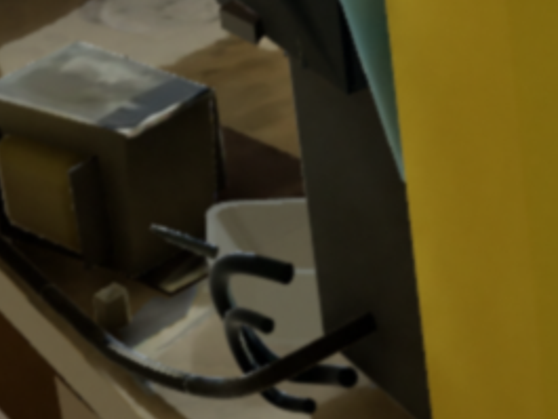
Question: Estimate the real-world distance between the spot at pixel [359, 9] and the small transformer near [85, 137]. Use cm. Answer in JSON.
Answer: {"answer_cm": 28}

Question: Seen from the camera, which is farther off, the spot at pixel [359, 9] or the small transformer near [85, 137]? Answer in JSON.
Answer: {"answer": "small transformer near [85, 137]"}

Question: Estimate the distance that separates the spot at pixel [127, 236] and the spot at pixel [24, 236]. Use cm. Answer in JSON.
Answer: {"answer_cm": 5}

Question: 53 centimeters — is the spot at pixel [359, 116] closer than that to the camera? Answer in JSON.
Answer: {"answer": false}

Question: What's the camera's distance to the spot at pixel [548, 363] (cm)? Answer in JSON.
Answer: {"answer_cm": 77}

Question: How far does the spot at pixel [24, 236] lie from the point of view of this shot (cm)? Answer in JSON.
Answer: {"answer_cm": 108}

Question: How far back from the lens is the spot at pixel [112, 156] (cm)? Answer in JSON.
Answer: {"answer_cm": 103}

